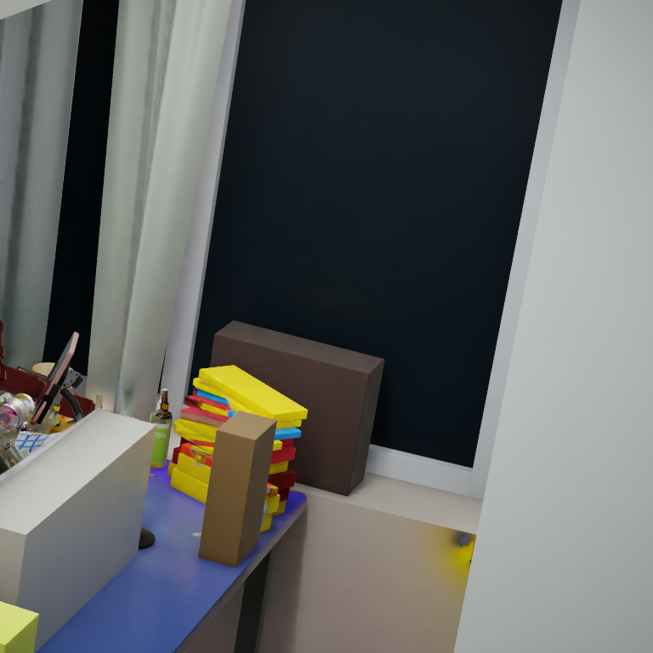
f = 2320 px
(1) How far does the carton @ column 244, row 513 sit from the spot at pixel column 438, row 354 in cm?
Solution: Roughly 65 centimetres
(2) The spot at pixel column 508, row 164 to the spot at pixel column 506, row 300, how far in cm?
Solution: Roughly 26 centimetres
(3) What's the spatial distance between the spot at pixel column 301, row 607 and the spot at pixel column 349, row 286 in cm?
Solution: Roughly 62 centimetres
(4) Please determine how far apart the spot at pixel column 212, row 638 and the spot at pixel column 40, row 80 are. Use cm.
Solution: Roughly 113 centimetres
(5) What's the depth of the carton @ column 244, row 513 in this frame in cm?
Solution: Roughly 397 centimetres
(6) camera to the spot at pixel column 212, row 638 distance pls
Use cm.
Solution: Roughly 450 centimetres
